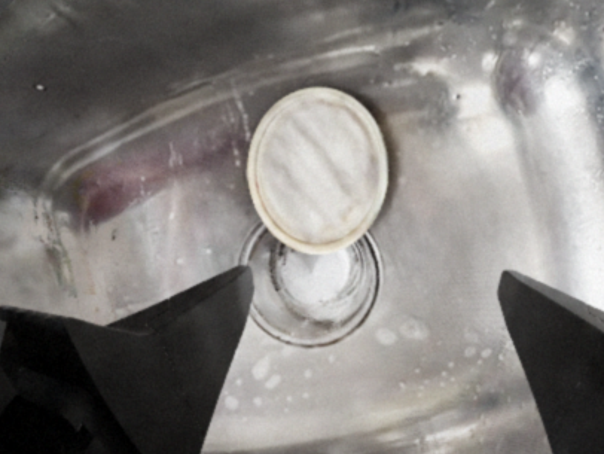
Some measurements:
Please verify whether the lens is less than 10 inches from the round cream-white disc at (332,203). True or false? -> True
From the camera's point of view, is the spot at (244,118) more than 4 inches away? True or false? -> True
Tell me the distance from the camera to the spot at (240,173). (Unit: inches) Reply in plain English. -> Somewhere near 8.4 inches.
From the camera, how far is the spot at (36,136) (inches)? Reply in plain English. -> About 6.8 inches from the camera.
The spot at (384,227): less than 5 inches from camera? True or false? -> False
